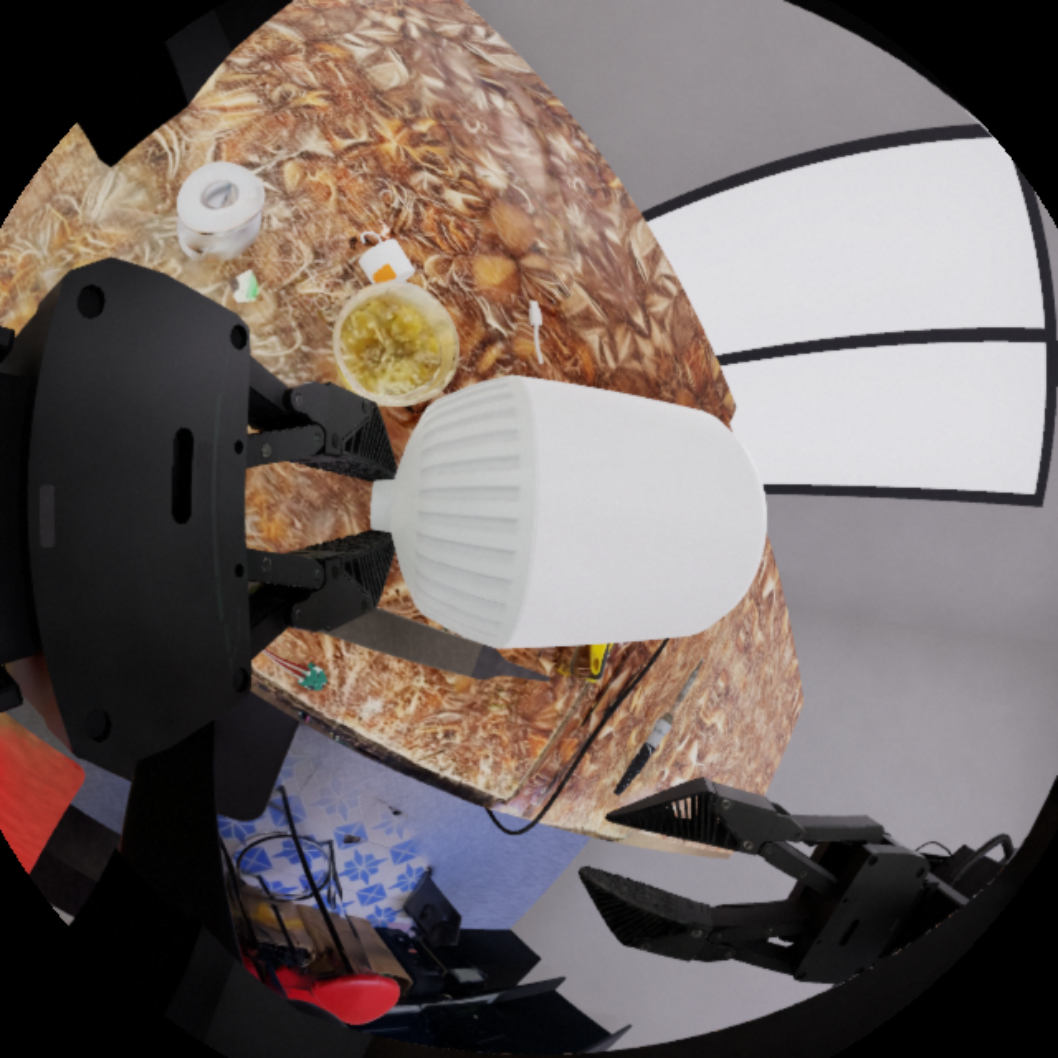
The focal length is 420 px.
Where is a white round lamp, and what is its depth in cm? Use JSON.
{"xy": [523, 556], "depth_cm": 13.7}
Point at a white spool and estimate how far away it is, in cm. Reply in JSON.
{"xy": [210, 217], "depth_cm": 12.4}
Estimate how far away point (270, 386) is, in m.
0.097
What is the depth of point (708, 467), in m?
0.160
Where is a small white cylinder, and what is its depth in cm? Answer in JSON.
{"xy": [387, 255], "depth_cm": 19.4}
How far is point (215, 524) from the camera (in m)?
0.063
